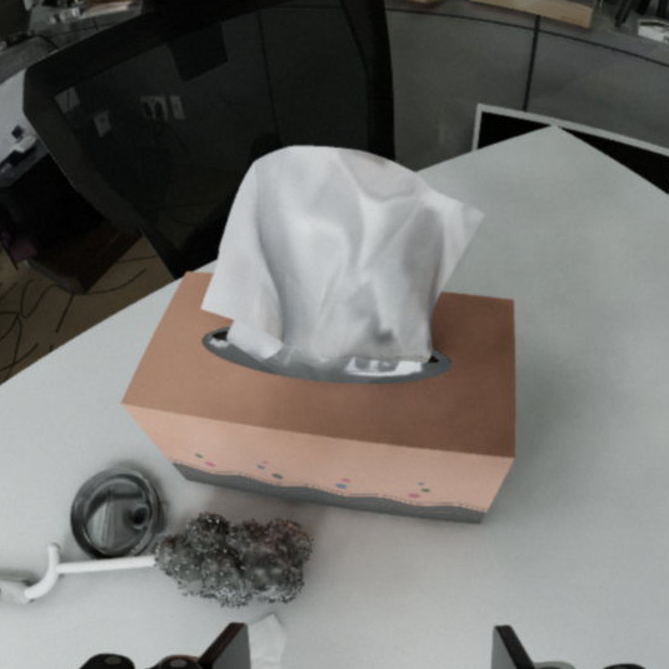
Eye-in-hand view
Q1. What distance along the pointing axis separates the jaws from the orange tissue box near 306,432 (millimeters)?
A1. 87mm

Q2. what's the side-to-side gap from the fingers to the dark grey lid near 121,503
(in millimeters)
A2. 214mm to the left

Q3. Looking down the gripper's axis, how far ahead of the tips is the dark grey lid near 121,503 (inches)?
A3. 7.1in

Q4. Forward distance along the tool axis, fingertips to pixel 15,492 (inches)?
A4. 7.3in

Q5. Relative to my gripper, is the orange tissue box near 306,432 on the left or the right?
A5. left

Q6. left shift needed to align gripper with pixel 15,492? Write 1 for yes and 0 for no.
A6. 1

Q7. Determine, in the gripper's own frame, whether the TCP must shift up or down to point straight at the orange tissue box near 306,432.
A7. up

